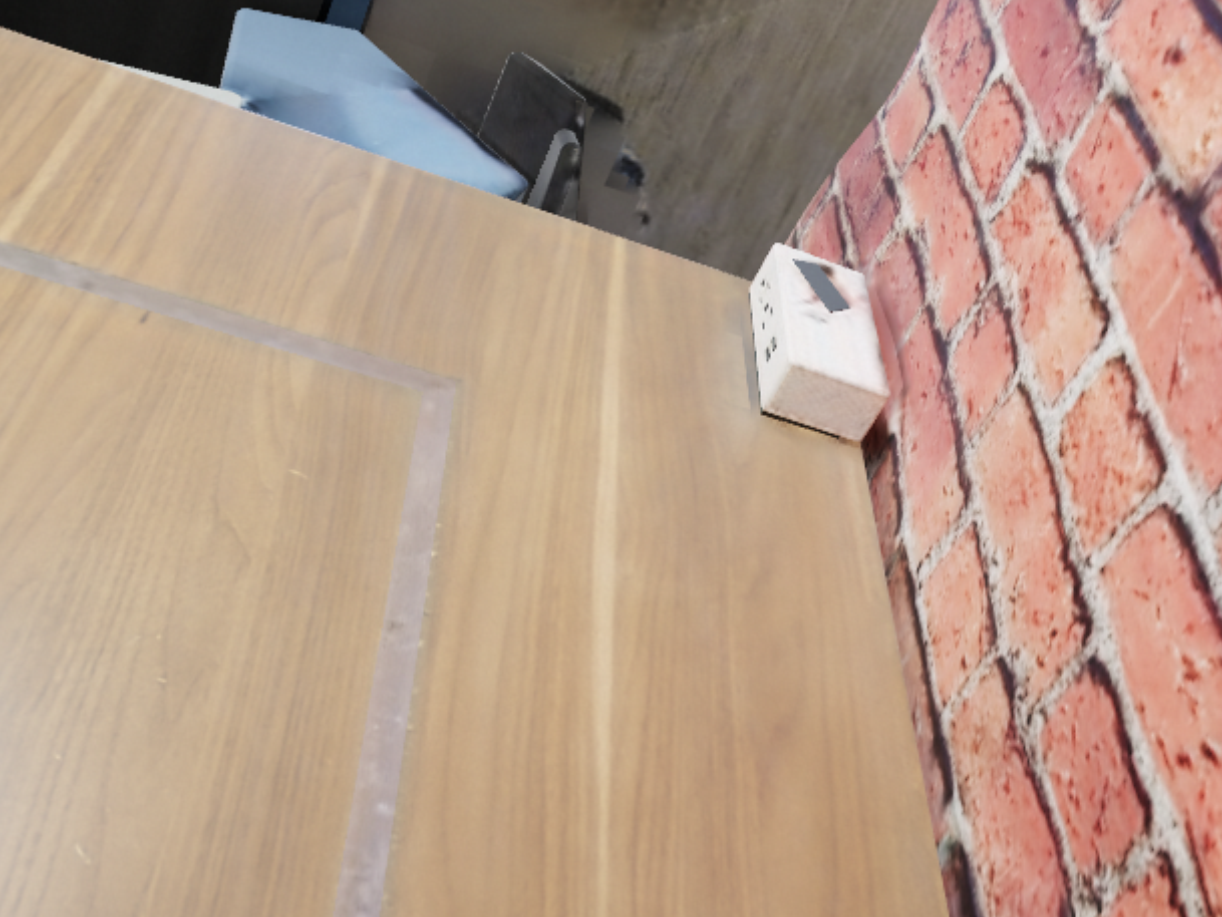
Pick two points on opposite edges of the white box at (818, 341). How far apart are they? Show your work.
Physical span ≈ 8.1 cm
Opposite edges: (754, 348), (876, 336)
Apparent span = √((876 − 754)² + (348 − 336)²) = 123 px
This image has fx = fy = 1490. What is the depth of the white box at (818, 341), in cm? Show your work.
Depth = focal length × physical span / apparent span = 1490 × 8.1 / 123 = 98.1 cm
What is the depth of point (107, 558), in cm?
65.5
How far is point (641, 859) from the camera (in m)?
0.645
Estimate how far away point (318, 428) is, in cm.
77.4
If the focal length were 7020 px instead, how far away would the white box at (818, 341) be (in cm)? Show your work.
Depth = focal length × physical span / apparent span = 7020 × 8.1 / 123 = 462.3 cm
